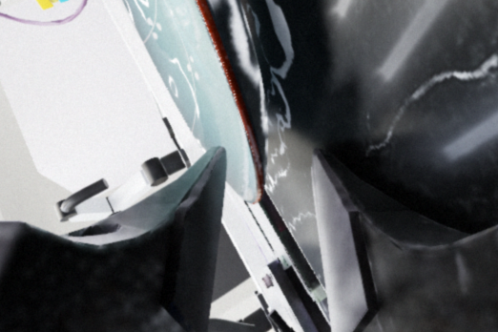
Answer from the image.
Question: Which is closer to the gripper's jaws: the point at (178,8), or the point at (291,3)?
Answer: The point at (291,3).

Question: Are you pointing at the point at (268,108) closely enough that the miss is under 4 centimetres?
Answer: Yes.

Question: Going 7.2 centimetres along the direction the fingers point: short of the point at (268,108) still?
Answer: No.

